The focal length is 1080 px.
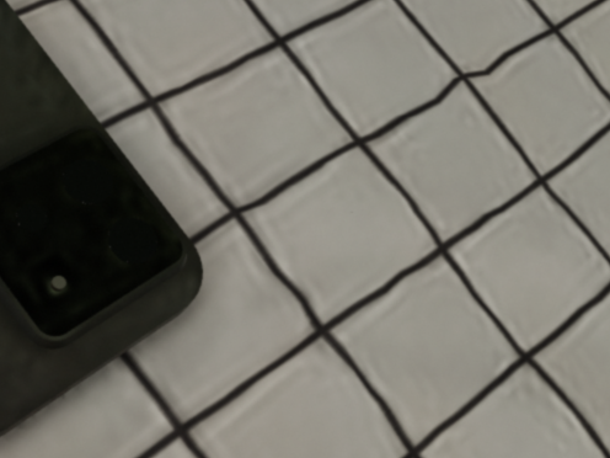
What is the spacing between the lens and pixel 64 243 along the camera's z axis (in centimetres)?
24.8

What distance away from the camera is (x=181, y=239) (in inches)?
10.23

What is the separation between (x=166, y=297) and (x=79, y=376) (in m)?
0.029

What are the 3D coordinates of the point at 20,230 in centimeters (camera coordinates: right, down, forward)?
(-6.5, 0.0, 24.5)

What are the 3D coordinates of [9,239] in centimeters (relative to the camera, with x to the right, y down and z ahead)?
(-6.7, 0.2, 24.3)

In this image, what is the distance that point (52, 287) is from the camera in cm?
24.2

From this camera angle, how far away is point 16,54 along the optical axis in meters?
0.267

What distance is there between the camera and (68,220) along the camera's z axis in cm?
25.0

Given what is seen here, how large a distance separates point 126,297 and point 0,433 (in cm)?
4.1

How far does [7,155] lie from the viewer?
0.255m

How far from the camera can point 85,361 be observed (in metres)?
0.241

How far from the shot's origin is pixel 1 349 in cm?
23.5

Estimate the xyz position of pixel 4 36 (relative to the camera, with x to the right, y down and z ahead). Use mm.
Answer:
(-75, -48, 268)

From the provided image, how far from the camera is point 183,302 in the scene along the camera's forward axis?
0.842ft
